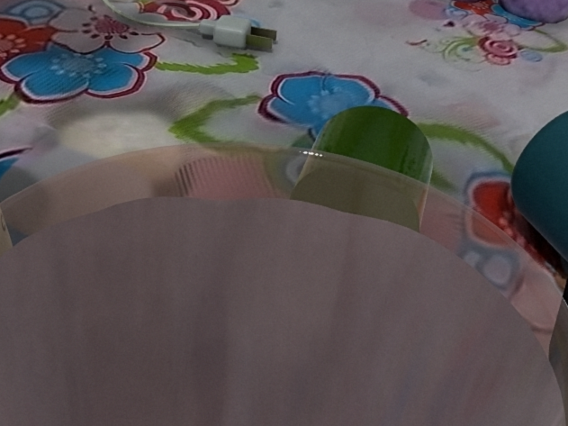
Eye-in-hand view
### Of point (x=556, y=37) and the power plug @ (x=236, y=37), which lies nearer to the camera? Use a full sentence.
Checking point (x=556, y=37) against the power plug @ (x=236, y=37), the one with less depth is the power plug @ (x=236, y=37).

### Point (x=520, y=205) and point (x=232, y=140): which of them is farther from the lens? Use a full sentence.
Between point (x=520, y=205) and point (x=232, y=140), the greater distance from the camera belongs to point (x=232, y=140).

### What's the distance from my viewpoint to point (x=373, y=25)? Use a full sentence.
The distance from the camera to point (x=373, y=25) is 47.3 centimetres.

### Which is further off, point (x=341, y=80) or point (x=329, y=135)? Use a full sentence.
As for point (x=341, y=80) and point (x=329, y=135), the farther away is point (x=341, y=80).

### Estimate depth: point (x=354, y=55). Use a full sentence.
The camera sees point (x=354, y=55) at a depth of 43.3 centimetres.

